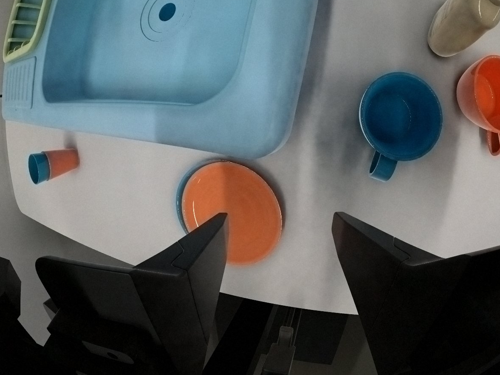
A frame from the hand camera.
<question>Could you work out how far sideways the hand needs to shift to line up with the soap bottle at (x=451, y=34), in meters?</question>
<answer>0.118 m to the right</answer>
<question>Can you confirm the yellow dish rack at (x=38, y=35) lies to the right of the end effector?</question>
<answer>No</answer>
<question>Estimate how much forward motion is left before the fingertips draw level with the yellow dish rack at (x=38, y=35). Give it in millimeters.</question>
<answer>76 mm</answer>
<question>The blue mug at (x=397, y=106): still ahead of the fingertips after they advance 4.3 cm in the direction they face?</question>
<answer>Yes</answer>
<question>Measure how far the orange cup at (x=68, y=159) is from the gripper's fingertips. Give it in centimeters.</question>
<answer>31.7 cm</answer>
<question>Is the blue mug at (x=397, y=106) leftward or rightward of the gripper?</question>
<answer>Right</answer>
